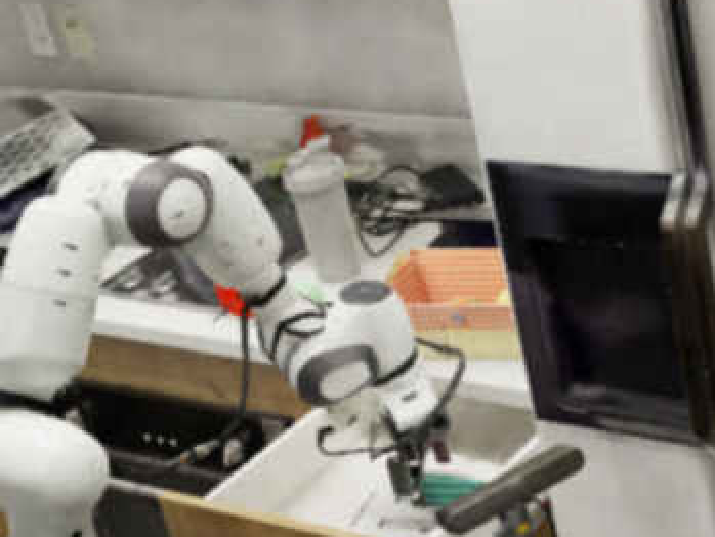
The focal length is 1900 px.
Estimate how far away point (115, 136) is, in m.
3.829
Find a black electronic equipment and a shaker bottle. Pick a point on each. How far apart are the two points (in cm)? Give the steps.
Black electronic equipment: at (443, 191), depth ≈ 323.7 cm
Shaker bottle: at (314, 218), depth ≈ 298.5 cm
Difference across the image ≈ 20.1 cm
Depth difference = 323.7 − 298.5 = 25.2 cm
Straight-line distance = √(difference across the image² + depth difference²) = √(20.1² + 25.2²) = 32.2 cm
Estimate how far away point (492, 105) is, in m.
2.203
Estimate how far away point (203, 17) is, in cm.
354.7
